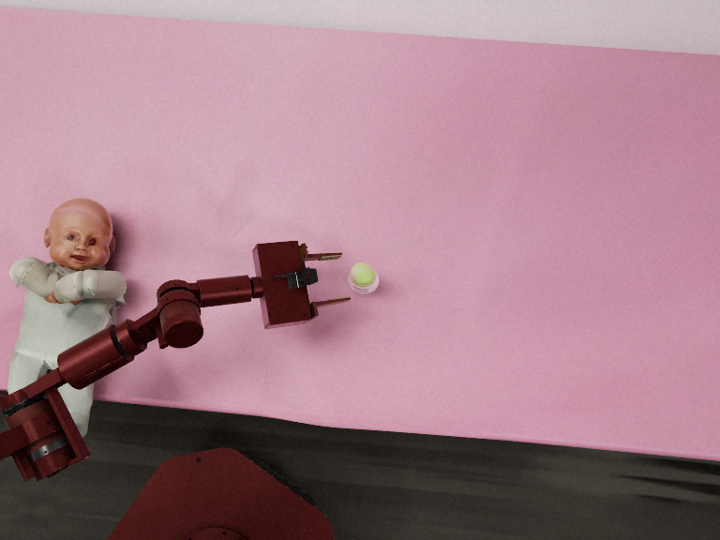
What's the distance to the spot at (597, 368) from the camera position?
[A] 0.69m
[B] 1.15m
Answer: [B]
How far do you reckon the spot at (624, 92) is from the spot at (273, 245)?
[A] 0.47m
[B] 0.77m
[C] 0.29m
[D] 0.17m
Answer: [B]
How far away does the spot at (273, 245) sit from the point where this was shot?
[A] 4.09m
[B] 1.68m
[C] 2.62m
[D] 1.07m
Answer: [D]
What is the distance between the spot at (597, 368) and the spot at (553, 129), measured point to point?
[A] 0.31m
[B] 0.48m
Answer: [B]
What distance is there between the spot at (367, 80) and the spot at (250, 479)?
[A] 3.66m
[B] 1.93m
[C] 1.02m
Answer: [C]
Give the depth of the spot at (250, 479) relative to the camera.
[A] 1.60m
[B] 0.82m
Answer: [A]
